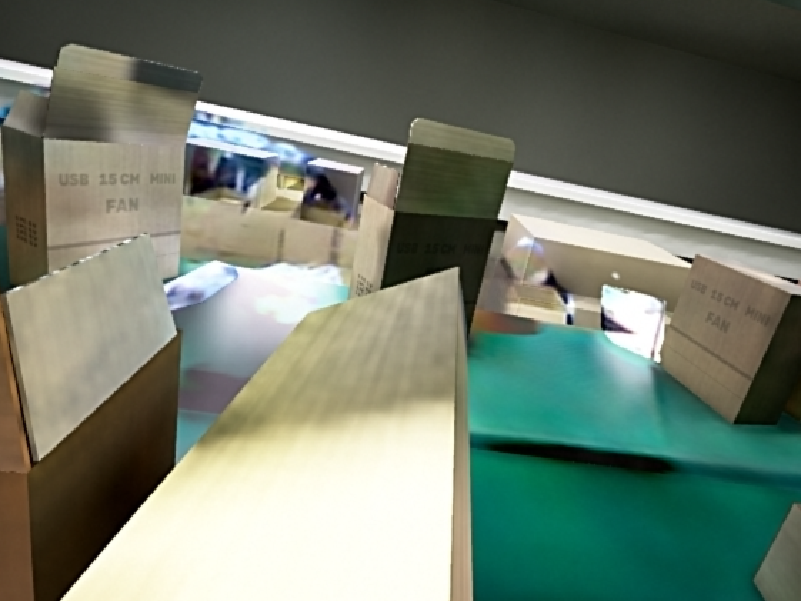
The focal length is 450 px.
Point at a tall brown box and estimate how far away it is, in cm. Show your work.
Location: (761, 323)
Opposite edges: (713, 408), (768, 273)
Apparent size = sqrt((768 - 713)**2 + (408 - 273)**2) = 146 px
Actual size ~ 24.5 cm
Distance = focal length * actual size / apparent size = 450 * 24.5 / 146 = 75.5 cm
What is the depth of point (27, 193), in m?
0.606
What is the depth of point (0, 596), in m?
0.145
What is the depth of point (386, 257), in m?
0.635
